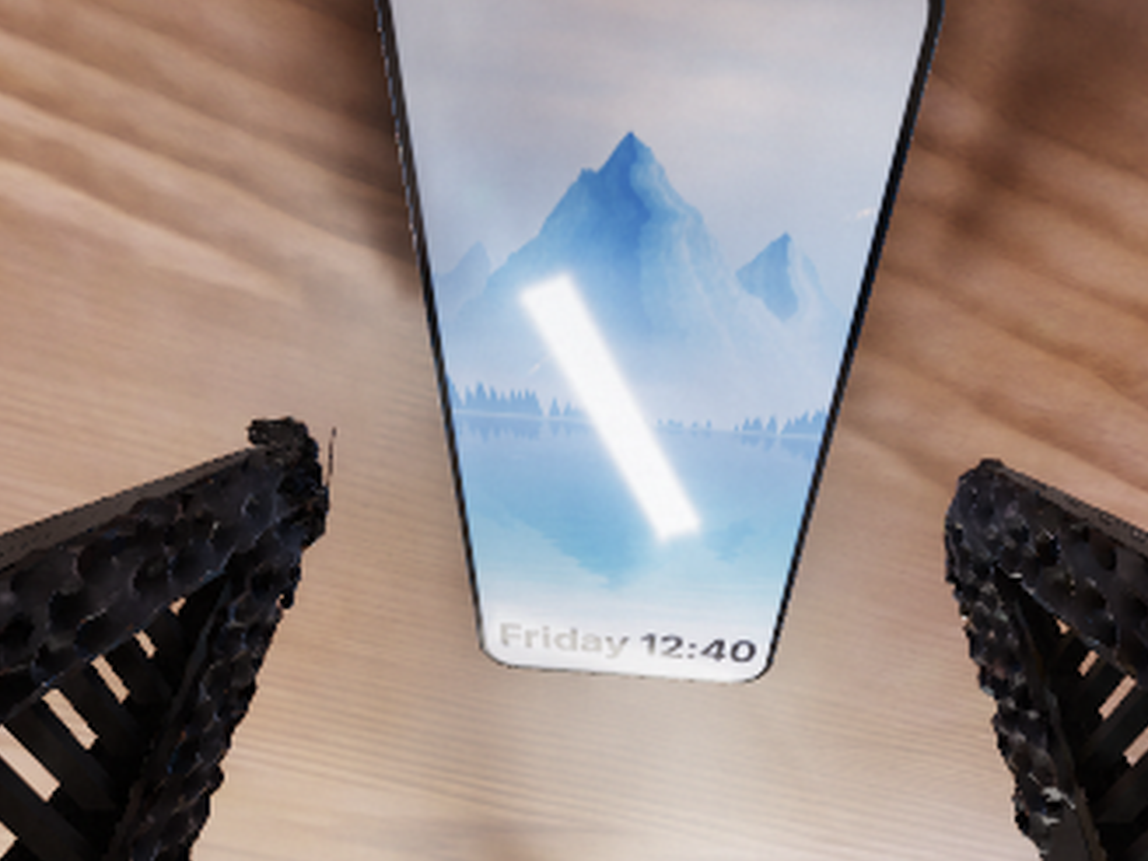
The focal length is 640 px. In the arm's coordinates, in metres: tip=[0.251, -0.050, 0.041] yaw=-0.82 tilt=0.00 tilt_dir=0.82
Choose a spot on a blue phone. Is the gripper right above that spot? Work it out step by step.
Blue phone: pixel (680, 250)
Going straight down, the gripper lands at: (645, 391)
Gap right in the image: about 0.004 m
Gap up in the image: about 0.028 m
Image right, in the arm's axes = (cos(yaw), sin(yaw)) = (cos(-0.82), sin(-0.82)) = (0.682, -0.731)
Image up, in the arm's axes = (-sin(yaw), cos(yaw)) = (0.731, 0.682)
Move = gap right * image right + gap up * image up = 0.004 * (0.682, -0.731) + 0.028 * (0.731, 0.682) = (0.023, 0.016) m
Target = tip + move = (0.251, -0.050) + (0.023, 0.016) = (0.274, -0.034) m
Length of the move = sqrt(0.023^2 + 0.016^2) = 0.028 m
Lined up (within 0.02 m)? 0.028 >= 0.02, so no
